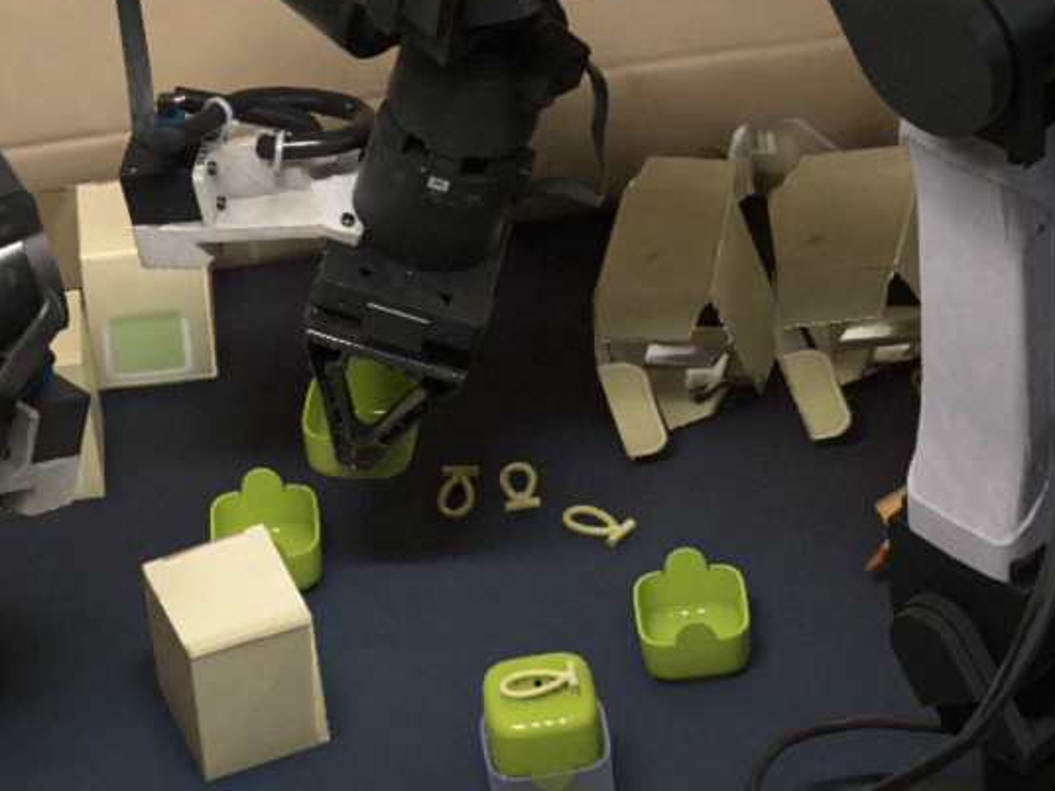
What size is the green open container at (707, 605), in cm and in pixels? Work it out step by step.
Physical size ≈ 4.3 cm
Opposite edges: (637, 620), (747, 607)
Apparent size = √((747 − 637)² + (620 − 607)²) = 111 px
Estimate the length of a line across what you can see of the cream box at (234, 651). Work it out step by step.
Physical size ≈ 8.6 cm
Opposite edges: (199, 545), (271, 760)
Apparent size = √((271 − 199)² + (760 − 545)²) = 227 px
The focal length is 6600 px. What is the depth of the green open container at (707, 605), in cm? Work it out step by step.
Depth = focal length × physical size / apparent size = 6600 × 4.3 / 111 = 255.7 cm
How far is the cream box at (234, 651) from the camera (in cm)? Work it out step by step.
Depth = focal length × physical size / apparent size = 6600 × 8.6 / 227 = 250.0 cm
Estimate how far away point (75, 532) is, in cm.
262.4
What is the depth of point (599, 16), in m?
2.689
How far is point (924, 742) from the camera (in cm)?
245.7
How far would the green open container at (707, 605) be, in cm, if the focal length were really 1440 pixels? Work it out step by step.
Depth = focal length × physical size / apparent size = 1440 × 4.3 / 111 = 55.8 cm
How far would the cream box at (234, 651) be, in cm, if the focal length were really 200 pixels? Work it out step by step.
Depth = focal length × physical size / apparent size = 200 × 8.6 / 227 = 7.6 cm
